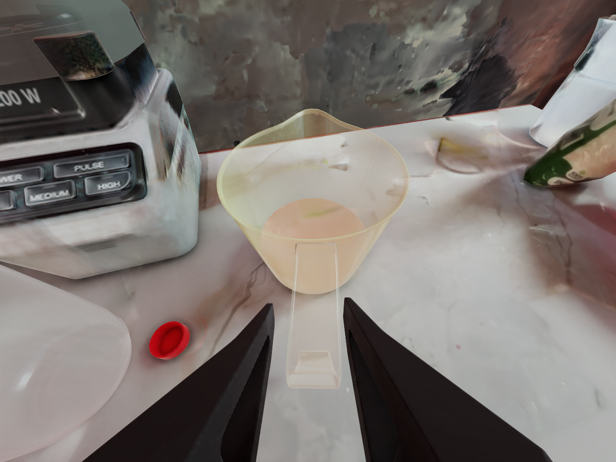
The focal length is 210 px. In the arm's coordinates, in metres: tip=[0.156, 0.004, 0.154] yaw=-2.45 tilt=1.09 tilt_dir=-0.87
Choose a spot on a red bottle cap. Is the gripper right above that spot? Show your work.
Red bottle cap: pixel (167, 342)
Spot straight below the gripper: (311, 347)
Offset right in the picture ~ -0.138 m
Offset up in the picture ~ 0.005 m
Picture right, in the arm's axes = (cos(yaw), sin(yaw)) = (cos(-2.45), sin(-2.45)) = (-0.770, -0.638)
Picture up, in the arm's axes = (-sin(yaw), cos(yaw)) = (0.638, -0.770)
Move = offset right * picture right + offset up * picture up = -0.138 * (-0.770, -0.638) + 0.005 * (0.638, -0.770) = (0.109, 0.084) m
New position = tip + move = (0.156, 0.004) + (0.109, 0.084) = (0.265, 0.088) m
Length of the move = sqrt(0.109**2 + 0.084**2) = 0.138 m
Lined up (within 0.02 m)? 0.138 >= 0.02, so no
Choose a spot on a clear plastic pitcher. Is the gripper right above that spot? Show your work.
Clear plastic pitcher: pixel (283, 191)
Spot straight below the gripper: (311, 347)
Offset right in the picture ~ -0.029 m
Offset up in the picture ~ 0.153 m
Picture right, in the arm's axes = (cos(yaw), sin(yaw)) = (cos(-2.45), sin(-2.45)) = (-0.770, -0.638)
Picture up, in the arm's axes = (-sin(yaw), cos(yaw)) = (0.638, -0.770)
Move = offset right * picture right + offset up * picture up = -0.029 * (-0.770, -0.638) + 0.153 * (0.638, -0.770) = (0.120, -0.099) m
New position = tip + move = (0.156, 0.004) + (0.120, -0.099) = (0.276, -0.095) m
Length of the move = sqrt(0.120**2 + (-0.099)**2) = 0.156 m
Lined up (within 0.02 m)? 0.156 >= 0.02, so no
